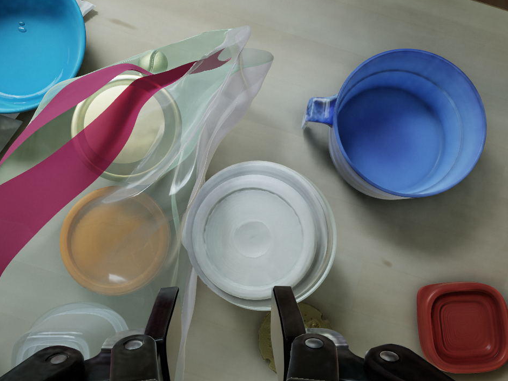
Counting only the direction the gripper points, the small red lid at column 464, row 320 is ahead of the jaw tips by 0.161 meters.
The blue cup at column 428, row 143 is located 0.271 meters from the end effector's fingertips.
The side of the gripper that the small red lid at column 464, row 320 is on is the right.
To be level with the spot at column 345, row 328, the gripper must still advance 0.162 meters.
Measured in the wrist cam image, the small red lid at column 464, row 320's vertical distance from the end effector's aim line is 0.091 meters down.
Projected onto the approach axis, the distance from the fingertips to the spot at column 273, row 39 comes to 0.251 meters.
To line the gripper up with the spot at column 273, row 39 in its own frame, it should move 0.038 meters to the right and 0.120 meters up.
